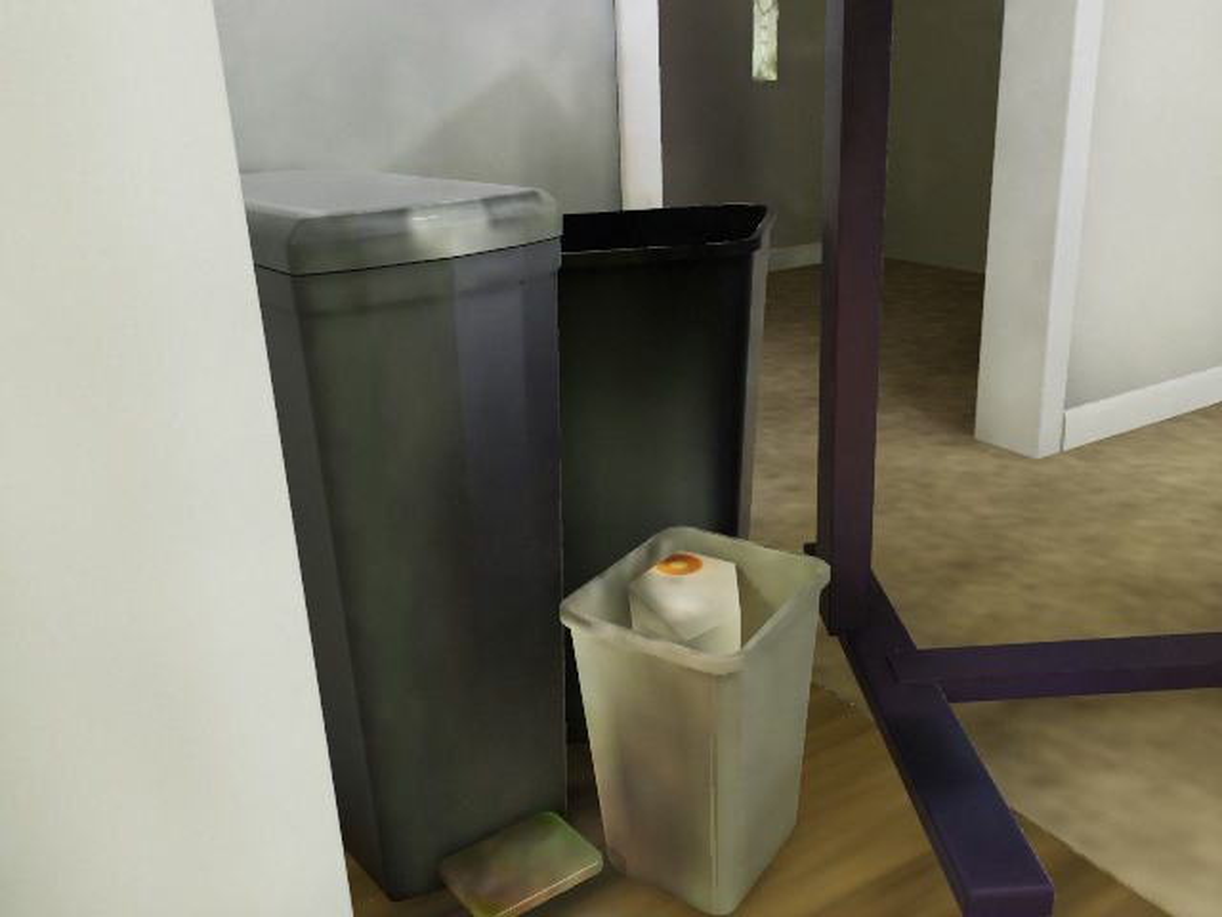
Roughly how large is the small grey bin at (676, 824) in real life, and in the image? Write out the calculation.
Actual size ≈ 33.5 cm
Opposite edges: (653, 888), (703, 529)
Size in the image = √((703 - 653)² + (888 - 529)²) = 362 px
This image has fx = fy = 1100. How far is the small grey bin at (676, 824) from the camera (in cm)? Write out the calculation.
Distance = focal length × actual size / size in the image = 1100 × 33.5 / 362 = 101.8 cm
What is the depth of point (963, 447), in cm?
207.4
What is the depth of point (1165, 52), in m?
1.900
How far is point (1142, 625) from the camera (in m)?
1.417
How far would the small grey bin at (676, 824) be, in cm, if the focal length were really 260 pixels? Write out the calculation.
Distance = focal length × actual size / size in the image = 260 × 33.5 / 362 = 24.1 cm
